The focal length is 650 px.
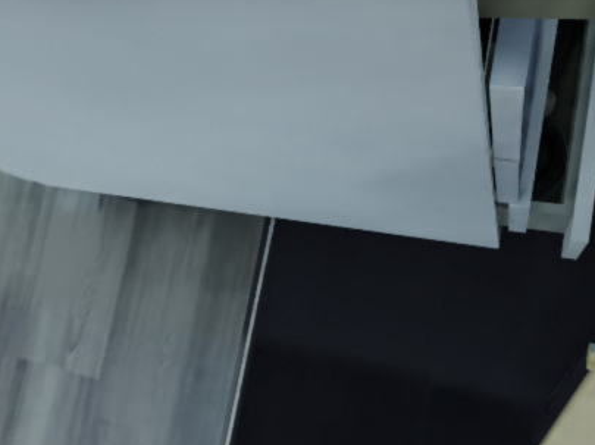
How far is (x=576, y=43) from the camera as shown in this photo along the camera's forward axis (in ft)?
2.905

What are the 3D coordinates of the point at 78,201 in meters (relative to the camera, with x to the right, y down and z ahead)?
(-0.425, -0.040, 1.254)

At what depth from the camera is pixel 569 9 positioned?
1.058ft

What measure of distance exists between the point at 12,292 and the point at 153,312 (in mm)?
320

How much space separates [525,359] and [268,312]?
404mm

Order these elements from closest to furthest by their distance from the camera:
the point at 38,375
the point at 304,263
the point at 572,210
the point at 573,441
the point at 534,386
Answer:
1. the point at 573,441
2. the point at 572,210
3. the point at 534,386
4. the point at 304,263
5. the point at 38,375

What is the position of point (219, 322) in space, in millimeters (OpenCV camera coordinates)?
(-134, 172, 1117)

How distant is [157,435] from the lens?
111.1 cm

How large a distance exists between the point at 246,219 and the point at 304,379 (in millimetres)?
290

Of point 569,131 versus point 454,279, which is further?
point 454,279

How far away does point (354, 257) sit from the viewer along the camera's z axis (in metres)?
1.068

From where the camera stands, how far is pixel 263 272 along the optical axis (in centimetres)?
110.8

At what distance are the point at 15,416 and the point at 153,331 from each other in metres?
0.328

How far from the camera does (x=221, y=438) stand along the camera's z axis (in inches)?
42.43

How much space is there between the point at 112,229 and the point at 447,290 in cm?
62.0

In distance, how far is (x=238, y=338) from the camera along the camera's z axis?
3.612 ft

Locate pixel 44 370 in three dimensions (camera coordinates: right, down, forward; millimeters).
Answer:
(-474, 278, 1205)

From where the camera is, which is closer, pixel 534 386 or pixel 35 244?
pixel 534 386

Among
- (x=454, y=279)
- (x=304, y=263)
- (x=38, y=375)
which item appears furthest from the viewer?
(x=38, y=375)

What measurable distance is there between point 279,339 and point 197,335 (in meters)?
0.151

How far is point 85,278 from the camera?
121.6cm

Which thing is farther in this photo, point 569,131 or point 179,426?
point 179,426

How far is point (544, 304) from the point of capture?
96.9 centimetres
